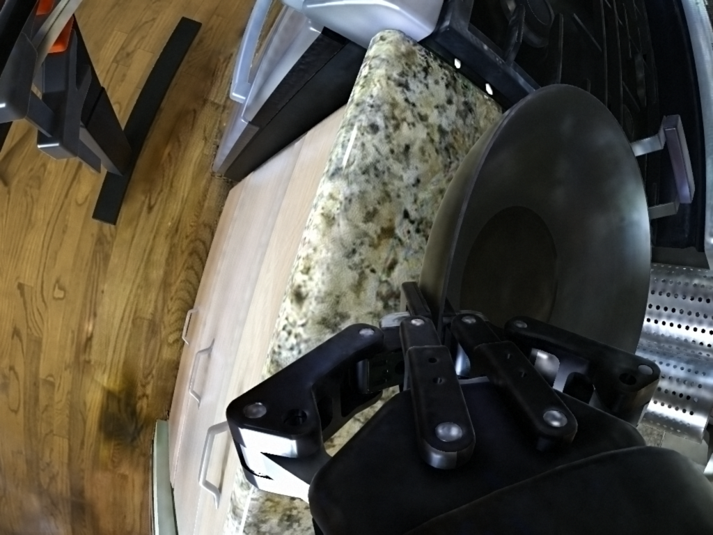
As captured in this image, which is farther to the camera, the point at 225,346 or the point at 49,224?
the point at 49,224

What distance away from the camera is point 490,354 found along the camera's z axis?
9.5 cm

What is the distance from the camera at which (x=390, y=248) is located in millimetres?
237

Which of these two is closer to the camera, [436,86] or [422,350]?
[422,350]

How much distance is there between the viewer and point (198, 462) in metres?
0.42

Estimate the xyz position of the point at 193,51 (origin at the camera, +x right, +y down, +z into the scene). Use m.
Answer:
(-0.513, -0.678, 0.930)

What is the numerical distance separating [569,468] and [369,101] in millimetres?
229

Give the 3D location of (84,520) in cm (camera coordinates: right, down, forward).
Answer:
(-100.4, 93.2, 84.8)

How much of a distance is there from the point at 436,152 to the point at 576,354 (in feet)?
0.61

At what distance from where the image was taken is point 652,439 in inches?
16.99

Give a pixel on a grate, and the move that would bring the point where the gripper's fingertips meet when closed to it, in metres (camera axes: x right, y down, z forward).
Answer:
(599, 52), offset (0.261, -0.272, 0.145)

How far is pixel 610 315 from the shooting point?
28.0 cm

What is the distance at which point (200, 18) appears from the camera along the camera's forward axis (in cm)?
91.8

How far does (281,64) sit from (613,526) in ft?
1.26

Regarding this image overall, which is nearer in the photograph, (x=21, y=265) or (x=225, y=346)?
(x=225, y=346)

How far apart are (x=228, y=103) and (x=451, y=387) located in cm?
115.2

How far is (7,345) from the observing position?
73.7 cm

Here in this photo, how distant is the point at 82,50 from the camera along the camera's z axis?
0.29 m
